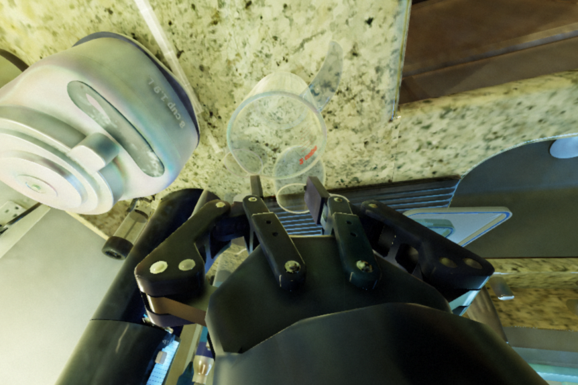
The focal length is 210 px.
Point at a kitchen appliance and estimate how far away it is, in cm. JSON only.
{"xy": [78, 107], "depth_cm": 24.1}
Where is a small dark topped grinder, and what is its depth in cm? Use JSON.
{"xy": [121, 243], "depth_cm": 50.0}
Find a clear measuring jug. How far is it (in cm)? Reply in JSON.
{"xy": [270, 147], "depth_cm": 32.6}
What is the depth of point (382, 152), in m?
0.37
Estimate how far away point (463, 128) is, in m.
0.32
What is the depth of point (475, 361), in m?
0.03
